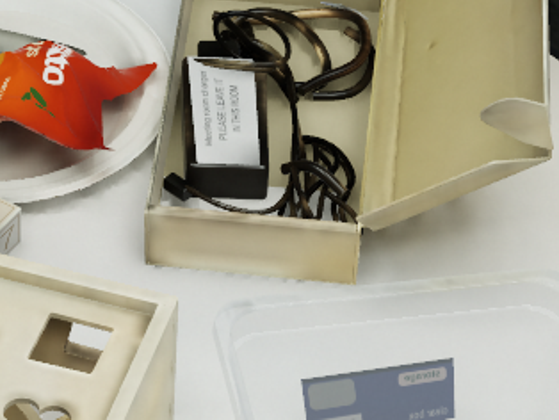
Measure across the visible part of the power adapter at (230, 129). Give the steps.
Real size ≈ 5.1 cm
Endpoints: (182, 129), (268, 129)
Apparent size = 268 − 182 = 86 px
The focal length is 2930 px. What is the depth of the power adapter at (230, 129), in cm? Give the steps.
Distance from the camera = focal length × real size ÷ apparent size = 2930 × 5.1 ÷ 86 = 173.8 cm
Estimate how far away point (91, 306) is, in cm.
148.7
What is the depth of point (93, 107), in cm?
174.4
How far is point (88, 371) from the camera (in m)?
1.526
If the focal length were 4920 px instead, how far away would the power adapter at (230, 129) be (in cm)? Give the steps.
Distance from the camera = focal length × real size ÷ apparent size = 4920 × 5.1 ÷ 86 = 291.8 cm
